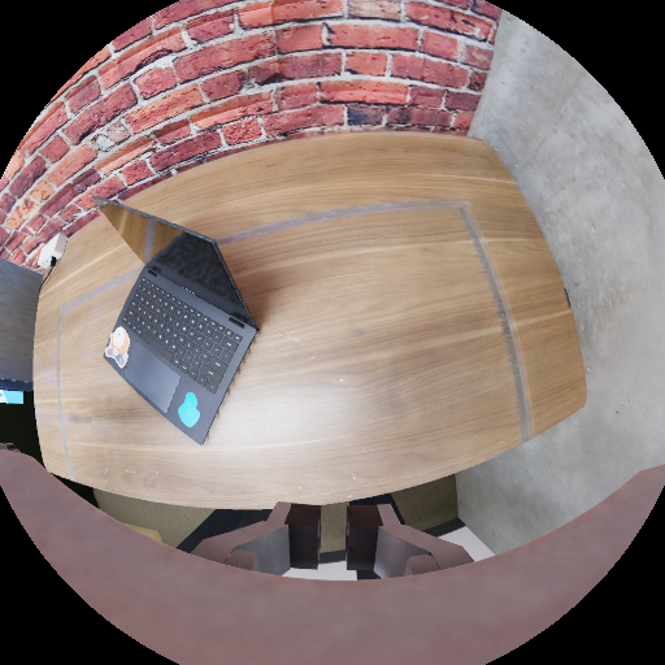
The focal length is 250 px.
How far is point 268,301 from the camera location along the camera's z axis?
15.36 inches

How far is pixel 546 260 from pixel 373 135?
49.1 cm

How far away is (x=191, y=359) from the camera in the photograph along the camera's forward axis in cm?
36.4

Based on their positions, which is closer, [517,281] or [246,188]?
[517,281]

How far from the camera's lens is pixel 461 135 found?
1.610ft

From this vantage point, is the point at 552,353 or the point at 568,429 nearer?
the point at 552,353

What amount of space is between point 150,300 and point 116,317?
11.6 centimetres

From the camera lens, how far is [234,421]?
356 mm

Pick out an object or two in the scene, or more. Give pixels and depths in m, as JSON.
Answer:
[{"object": "laptop", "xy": [212, 331], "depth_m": 0.372}, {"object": "white power outlet box", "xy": [62, 239], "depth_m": 0.428}]

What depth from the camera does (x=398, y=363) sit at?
36.9cm

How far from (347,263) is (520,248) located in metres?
0.374

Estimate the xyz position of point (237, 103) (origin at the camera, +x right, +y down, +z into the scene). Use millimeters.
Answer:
(-203, -487, 350)

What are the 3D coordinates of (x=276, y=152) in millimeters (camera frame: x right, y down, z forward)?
(-127, -406, 458)

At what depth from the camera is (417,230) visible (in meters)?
0.411

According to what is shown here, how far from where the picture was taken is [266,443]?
0.349 metres

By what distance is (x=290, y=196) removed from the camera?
430mm

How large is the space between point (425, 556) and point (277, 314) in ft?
1.224
